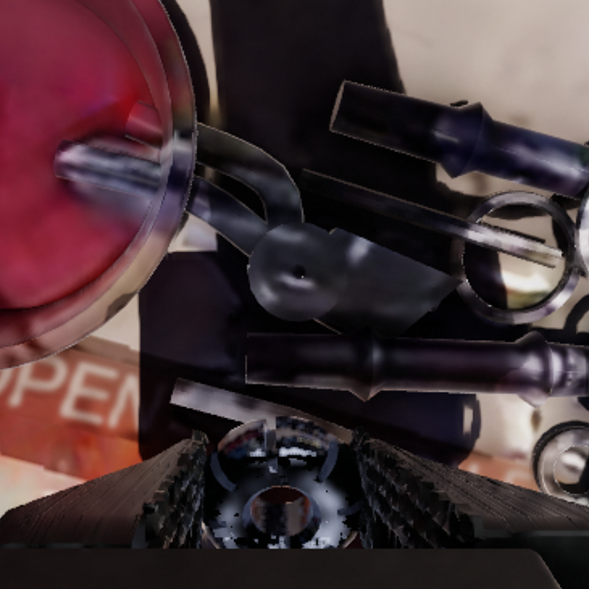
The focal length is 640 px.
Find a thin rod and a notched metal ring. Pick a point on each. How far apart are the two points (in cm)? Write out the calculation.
Thin rod: pixel (433, 217), depth ≈ 18.9 cm
Notched metal ring: pixel (250, 520), depth ≈ 14.9 cm
Offset in the image plane ≈ 9.2 cm
Depth offset = 18.9 - 14.9 = 4.0 cm
Total distance = √(offset in the image plane² + depth offset²) = √(9.2² + 4.0²) = 10.0 cm
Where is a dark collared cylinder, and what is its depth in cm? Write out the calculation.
Position in the image: (478, 144)
Edges: (339, 93), (588, 186)
Apparent size = √((588 - 339)² + (186 - 93)²) = 266 px
Actual size ≈ 7.5 cm
Depth = focal length × actual size / apparent size = 640 × 7.5 / 266 = 18.0 cm
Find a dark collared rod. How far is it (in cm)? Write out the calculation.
Position in the image: (363, 359)
Edges: (245, 358), (588, 371)
Apparent size = √((588 - 245)² + (371 - 358)²) = 343 px
Actual size ≈ 9.8 cm
Depth = focal length × actual size / apparent size = 640 × 9.8 / 343 = 18.3 cm
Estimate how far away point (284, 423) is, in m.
0.147
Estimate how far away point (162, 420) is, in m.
0.202
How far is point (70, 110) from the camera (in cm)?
19.1
